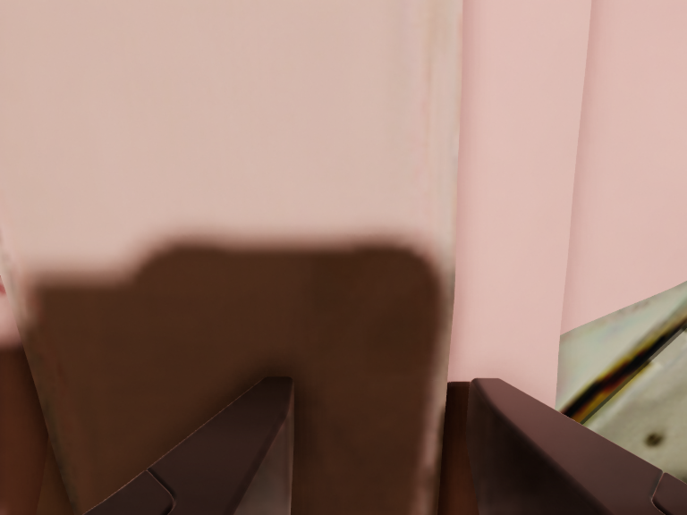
The point at (138, 514) is at a depth of 6.3 cm.
The estimated depth of the point at (301, 140) from the camera is 10.0 cm.
The depth of the point at (271, 118) is 9.9 cm.
